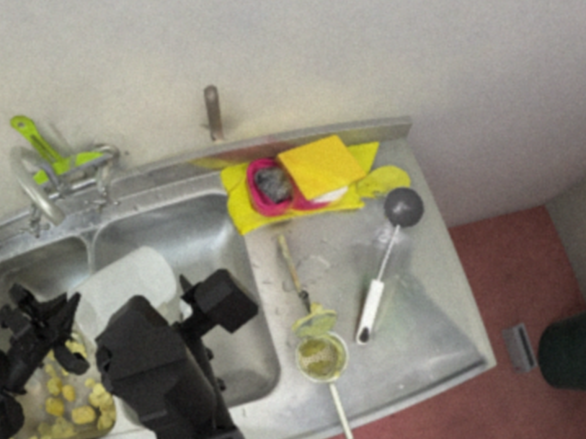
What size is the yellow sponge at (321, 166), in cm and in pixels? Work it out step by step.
Actual size ≈ 12.5 cm
Opposite edges: (291, 177), (352, 155)
Apparent size = √((352 − 291)² + (177 − 155)²) = 65 px
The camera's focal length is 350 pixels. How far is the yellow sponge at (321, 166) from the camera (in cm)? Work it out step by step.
Distance from the camera = focal length × actual size ÷ apparent size = 350 × 12.5 ÷ 65 = 67.3 cm
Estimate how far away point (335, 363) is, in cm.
61.5
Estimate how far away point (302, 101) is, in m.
0.595
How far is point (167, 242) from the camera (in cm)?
74.8
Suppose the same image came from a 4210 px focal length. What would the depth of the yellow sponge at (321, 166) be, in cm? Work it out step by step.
Distance from the camera = focal length × actual size ÷ apparent size = 4210 × 12.5 ÷ 65 = 809.6 cm
